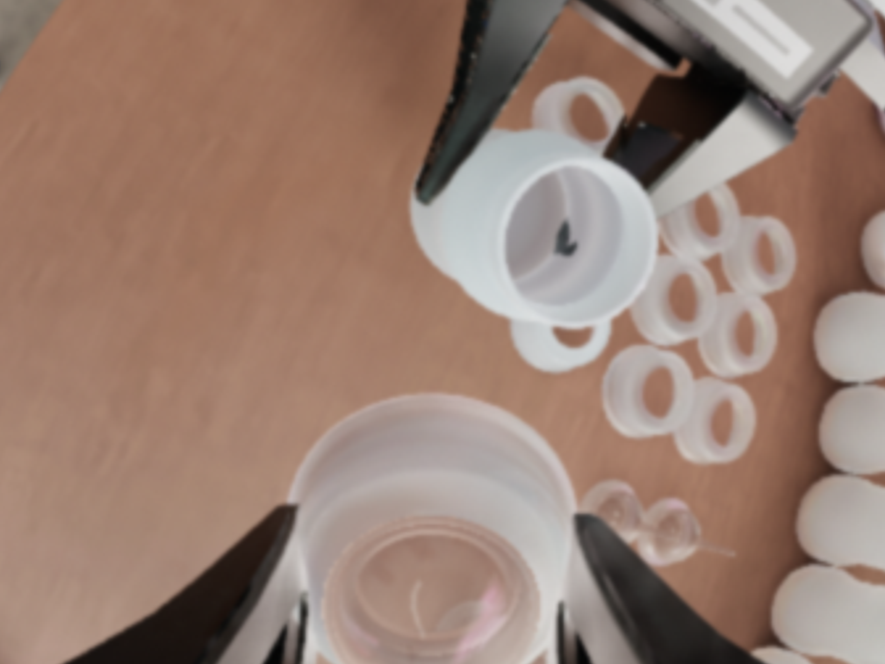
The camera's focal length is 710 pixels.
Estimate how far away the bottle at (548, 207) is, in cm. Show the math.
Real size: about 4.7 cm
Edge pixels: (483, 305), (588, 148)
Apparent size = sqrt((588 - 483)^2 + (305 - 148)^2) = 189 px
Distance = focal length * real size / apparent size = 710 * 4.7 / 189 = 17.7 cm
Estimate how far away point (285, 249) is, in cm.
28.1
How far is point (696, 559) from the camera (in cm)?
32.4
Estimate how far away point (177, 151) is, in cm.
27.2
